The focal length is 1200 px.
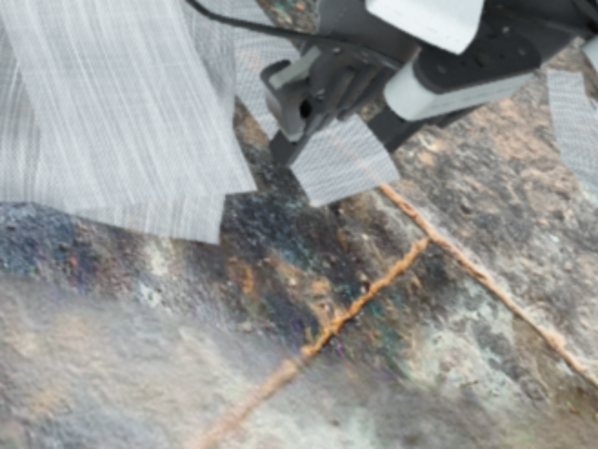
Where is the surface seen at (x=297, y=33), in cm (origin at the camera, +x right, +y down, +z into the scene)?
(-0.1, -12.1, 75.8)

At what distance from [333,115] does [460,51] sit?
0.525 feet

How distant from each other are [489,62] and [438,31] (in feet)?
0.195

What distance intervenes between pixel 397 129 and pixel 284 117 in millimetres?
149

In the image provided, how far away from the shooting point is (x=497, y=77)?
2.387ft

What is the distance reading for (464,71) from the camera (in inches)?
27.98

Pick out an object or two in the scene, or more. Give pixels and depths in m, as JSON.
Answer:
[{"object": "gray mesh offcut", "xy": [584, 159], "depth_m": 1.069}]

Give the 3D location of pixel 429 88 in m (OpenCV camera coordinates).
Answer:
(0.075, -0.078, 0.690)

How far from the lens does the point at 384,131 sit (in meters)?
0.911

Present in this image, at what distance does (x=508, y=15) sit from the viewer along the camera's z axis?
871mm

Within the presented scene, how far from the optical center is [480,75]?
0.718m

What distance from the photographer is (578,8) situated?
0.877m

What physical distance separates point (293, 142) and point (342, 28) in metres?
0.125

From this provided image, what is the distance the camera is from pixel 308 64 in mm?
772

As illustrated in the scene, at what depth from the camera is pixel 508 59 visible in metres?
0.744
